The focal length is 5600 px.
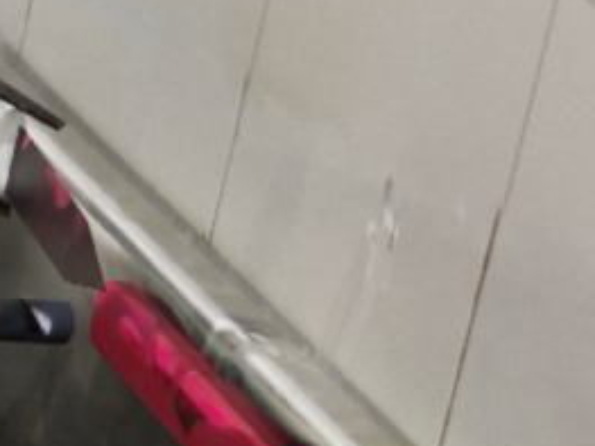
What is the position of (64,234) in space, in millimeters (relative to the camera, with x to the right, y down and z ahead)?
(-124, 6, 2987)

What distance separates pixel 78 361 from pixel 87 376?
17 mm

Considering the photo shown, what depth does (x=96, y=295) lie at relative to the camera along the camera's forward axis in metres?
3.184

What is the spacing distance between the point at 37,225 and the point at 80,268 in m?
0.072

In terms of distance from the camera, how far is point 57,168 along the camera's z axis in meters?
3.252

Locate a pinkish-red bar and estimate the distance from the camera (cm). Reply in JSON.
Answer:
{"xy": [240, 440], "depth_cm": 296.0}

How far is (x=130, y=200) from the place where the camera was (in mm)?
3211

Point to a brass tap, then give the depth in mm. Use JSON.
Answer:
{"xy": [19, 313], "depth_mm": 3177}

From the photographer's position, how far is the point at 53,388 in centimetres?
322.5

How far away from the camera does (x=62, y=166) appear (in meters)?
3.250

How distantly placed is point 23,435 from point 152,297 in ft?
0.584

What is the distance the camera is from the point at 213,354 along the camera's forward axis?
3.042 m

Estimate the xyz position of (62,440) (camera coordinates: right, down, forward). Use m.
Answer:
(-0.135, 0.124, 3.207)

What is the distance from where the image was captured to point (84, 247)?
295.9 centimetres

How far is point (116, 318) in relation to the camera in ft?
10.193
